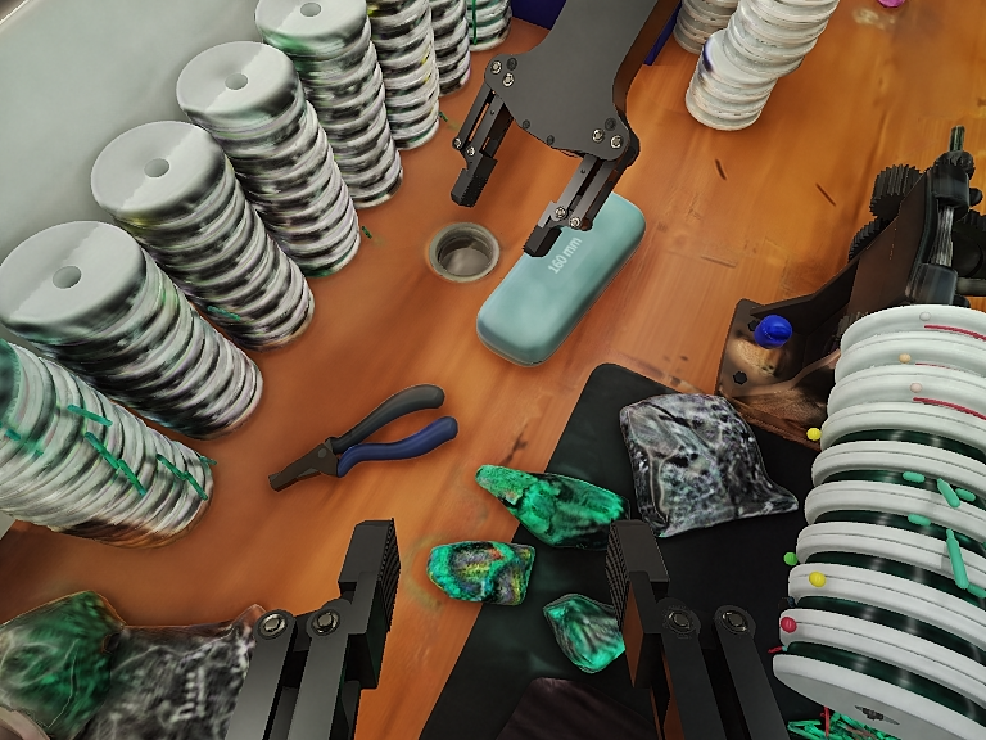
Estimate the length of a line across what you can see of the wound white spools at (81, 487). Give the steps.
True size: about 7.5 cm
Endpoints: (60, 533), (121, 406)
Size in the image = sqrt((121 - 60)^2 + (533 - 406)^2) = 141 px
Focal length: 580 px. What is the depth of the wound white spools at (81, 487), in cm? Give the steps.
Distance = focal length * true size / size in the image = 580 * 7.5 / 141 = 30.9 cm
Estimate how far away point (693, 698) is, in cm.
9.7
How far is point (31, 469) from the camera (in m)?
0.25
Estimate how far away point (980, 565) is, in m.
0.18
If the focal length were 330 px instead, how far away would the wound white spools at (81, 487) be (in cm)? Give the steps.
Distance = focal length * true size / size in the image = 330 * 7.5 / 141 = 17.6 cm
